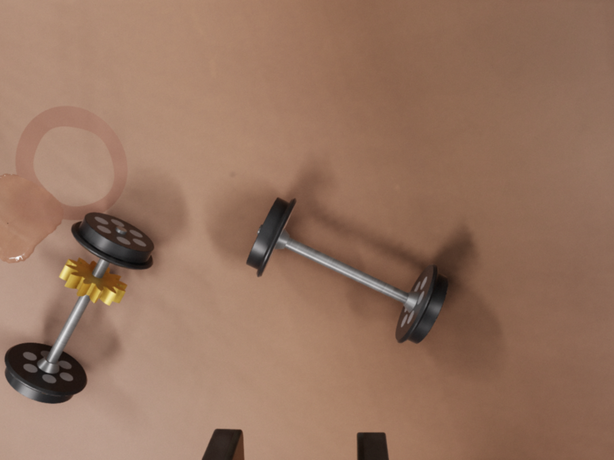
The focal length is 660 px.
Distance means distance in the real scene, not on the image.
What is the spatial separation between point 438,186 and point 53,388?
27.5 cm

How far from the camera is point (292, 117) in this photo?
423 millimetres

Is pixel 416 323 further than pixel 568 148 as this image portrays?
No

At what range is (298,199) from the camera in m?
0.432

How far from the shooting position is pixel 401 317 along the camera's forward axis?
1.391 feet

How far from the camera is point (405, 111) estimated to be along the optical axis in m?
0.418

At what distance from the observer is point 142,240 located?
1.384ft

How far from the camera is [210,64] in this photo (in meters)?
0.421

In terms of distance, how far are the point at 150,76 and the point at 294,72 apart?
0.093 metres

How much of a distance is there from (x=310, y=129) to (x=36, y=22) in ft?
0.612

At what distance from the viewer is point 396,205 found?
1.406 feet

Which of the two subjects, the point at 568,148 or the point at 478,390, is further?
the point at 478,390

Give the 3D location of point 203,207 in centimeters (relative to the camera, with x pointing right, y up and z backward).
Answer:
(-6.8, 1.5, -43.8)

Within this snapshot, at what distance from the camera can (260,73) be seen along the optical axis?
0.420 metres

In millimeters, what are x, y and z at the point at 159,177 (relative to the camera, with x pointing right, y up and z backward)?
(-97, 35, -436)

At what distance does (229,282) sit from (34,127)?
0.163 metres
